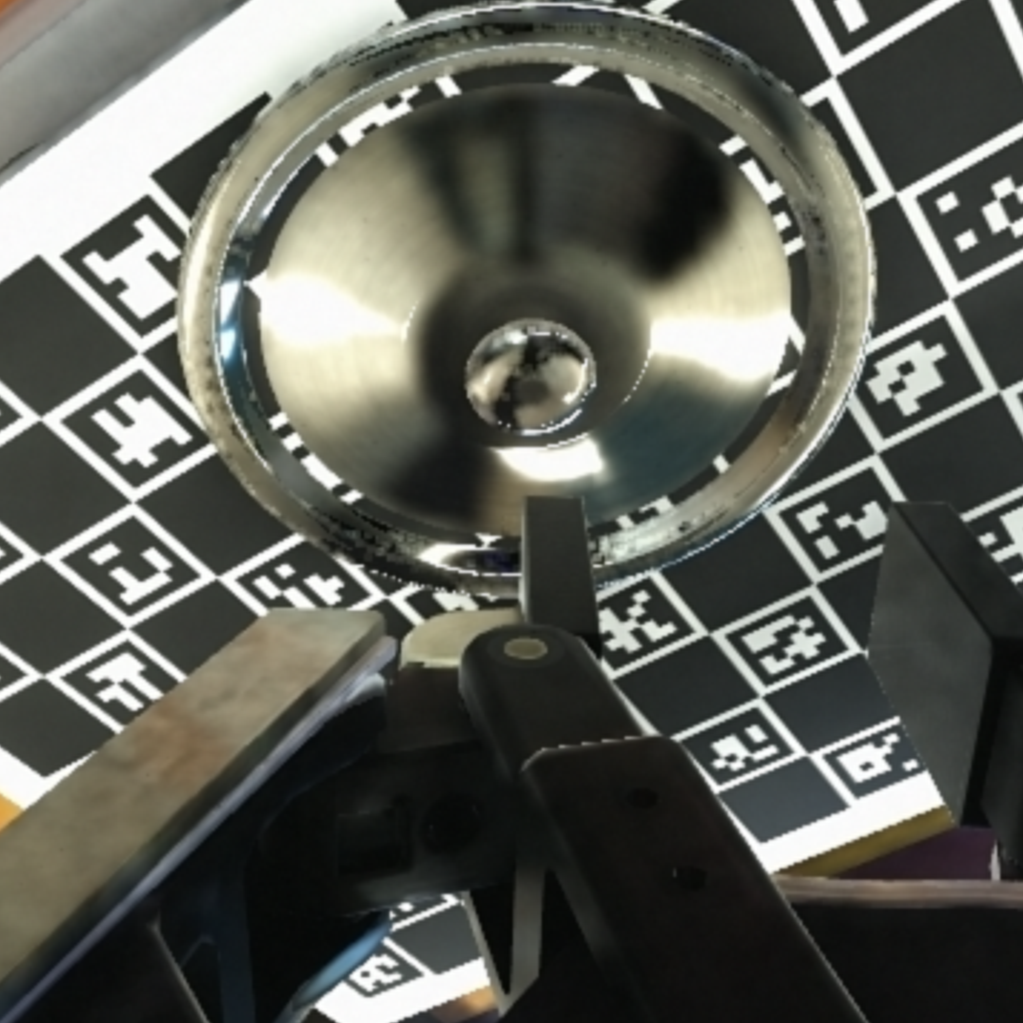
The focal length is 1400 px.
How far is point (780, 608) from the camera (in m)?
0.241
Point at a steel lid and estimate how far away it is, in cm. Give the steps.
Location: (634, 262)
Endpoints: (260, 309), (790, 309)
Span in the image = 790 - 260 = 530 px
Real span ~ 7.5 cm
Depth = focal length * real span / span in the image = 1400 * 7.5 / 530 = 19.8 cm
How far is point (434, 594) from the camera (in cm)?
23.6
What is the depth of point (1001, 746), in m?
0.134
